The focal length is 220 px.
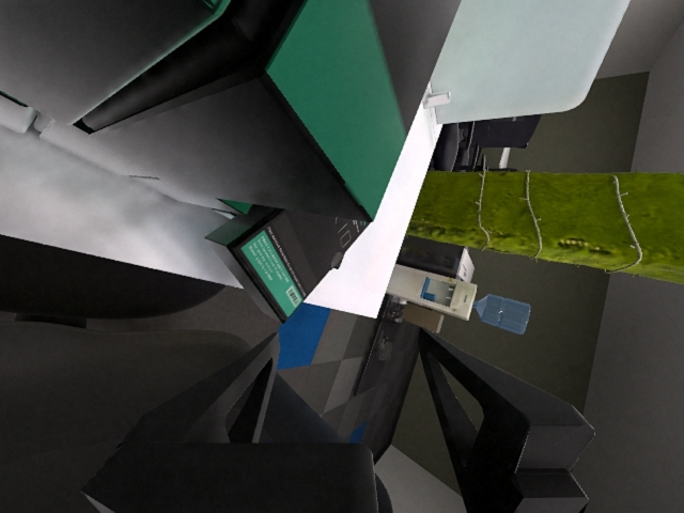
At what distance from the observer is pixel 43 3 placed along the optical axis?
27mm

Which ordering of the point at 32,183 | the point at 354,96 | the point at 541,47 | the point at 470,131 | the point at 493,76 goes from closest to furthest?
the point at 354,96
the point at 32,183
the point at 541,47
the point at 493,76
the point at 470,131

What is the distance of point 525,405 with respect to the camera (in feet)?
0.223

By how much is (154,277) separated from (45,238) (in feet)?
0.968

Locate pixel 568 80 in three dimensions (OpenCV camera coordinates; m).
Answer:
(0.446, -0.347, 0.441)

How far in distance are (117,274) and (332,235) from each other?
369 millimetres

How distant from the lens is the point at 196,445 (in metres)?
0.060

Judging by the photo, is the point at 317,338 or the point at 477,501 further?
the point at 317,338

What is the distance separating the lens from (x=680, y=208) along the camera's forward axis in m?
0.743

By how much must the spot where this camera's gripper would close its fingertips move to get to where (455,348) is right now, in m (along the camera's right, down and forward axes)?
(0.050, -0.007, -0.035)

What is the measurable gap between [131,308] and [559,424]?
0.538m

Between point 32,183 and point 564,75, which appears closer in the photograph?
point 32,183

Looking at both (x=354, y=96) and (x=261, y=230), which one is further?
(x=261, y=230)

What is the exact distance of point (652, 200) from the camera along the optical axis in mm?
783

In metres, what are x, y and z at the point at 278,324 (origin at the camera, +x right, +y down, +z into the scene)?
(-0.385, 0.410, 1.352)

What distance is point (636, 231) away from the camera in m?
0.778

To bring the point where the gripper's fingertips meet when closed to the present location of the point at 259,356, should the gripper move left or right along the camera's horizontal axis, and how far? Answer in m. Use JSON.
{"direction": "left", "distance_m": 0.045}

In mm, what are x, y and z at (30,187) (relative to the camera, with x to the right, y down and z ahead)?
(-192, -43, 138)

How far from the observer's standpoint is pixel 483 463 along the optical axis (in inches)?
3.21

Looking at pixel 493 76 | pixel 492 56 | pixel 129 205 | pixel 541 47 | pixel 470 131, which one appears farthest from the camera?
pixel 470 131

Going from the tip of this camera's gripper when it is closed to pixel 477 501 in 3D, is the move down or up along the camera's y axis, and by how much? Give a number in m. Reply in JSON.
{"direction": "down", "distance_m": 0.042}

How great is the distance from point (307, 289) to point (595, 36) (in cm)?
62.6

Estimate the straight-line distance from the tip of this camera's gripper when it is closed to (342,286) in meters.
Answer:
0.322

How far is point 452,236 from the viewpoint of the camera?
1.165 m

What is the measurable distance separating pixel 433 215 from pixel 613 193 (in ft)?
2.065

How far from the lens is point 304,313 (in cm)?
152.7
